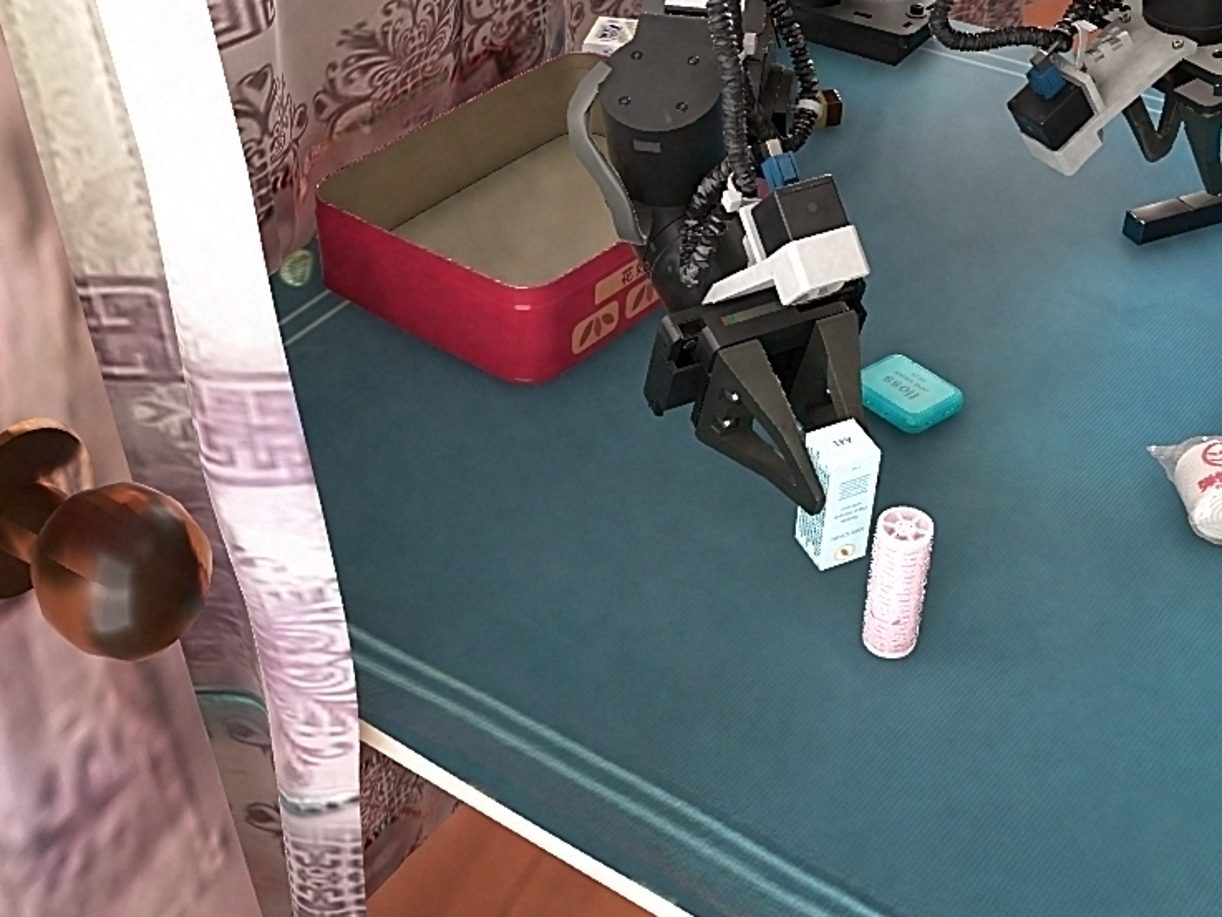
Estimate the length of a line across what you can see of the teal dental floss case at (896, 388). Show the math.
Physical span ≈ 5.2 cm
Opposite edges: (864, 369), (945, 418)
Span in the image = √((945 - 864)² + (418 - 369)²) = 95 px
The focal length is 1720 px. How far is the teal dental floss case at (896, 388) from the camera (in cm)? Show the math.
Distance from the camera = focal length × physical span / span in the image = 1720 × 5.2 / 95 = 94.1 cm
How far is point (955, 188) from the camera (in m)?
1.113
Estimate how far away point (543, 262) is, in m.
1.055
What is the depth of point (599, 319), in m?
0.973
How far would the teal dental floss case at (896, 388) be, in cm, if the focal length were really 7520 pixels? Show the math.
Distance from the camera = focal length × physical span / span in the image = 7520 × 5.2 / 95 = 411.6 cm
